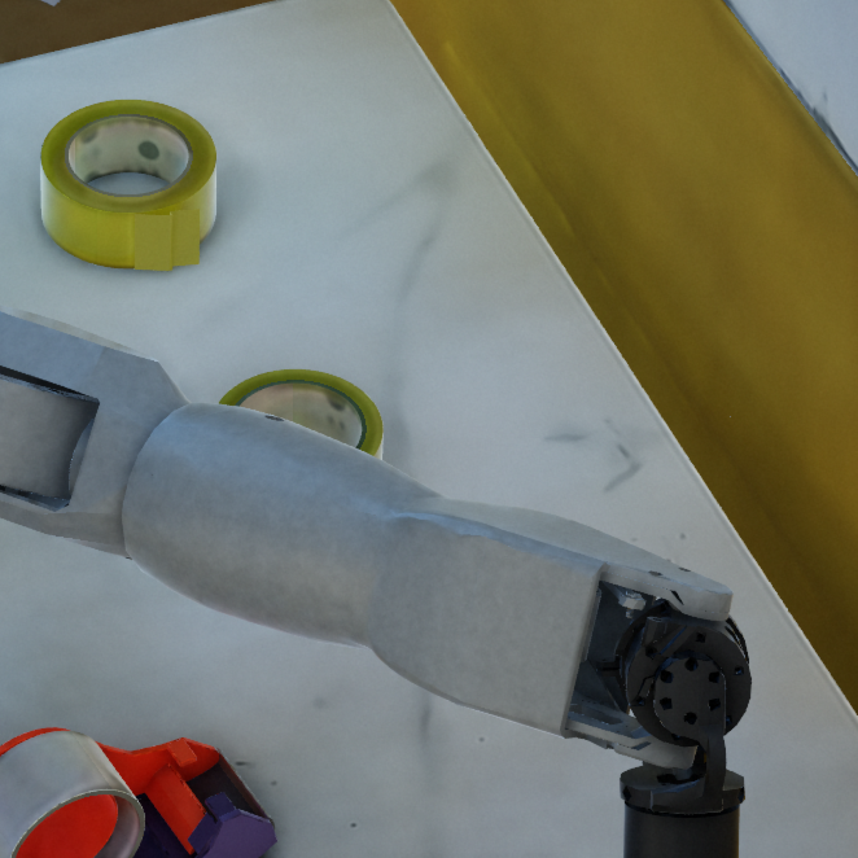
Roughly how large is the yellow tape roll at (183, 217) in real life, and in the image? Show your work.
Actual size ~ 10.9 cm
Edges: (41, 185), (216, 185)
Apparent size = 216 - 41 = 175 px
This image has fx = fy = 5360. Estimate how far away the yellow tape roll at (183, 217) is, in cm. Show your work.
Depth = focal length * actual size / apparent size = 5360 * 10.9 / 175 = 333.9 cm
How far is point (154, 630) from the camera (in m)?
3.112
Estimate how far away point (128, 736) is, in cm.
304.7
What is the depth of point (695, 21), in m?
3.257
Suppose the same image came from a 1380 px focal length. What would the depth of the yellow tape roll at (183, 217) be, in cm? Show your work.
Depth = focal length * actual size / apparent size = 1380 * 10.9 / 175 = 86.0 cm
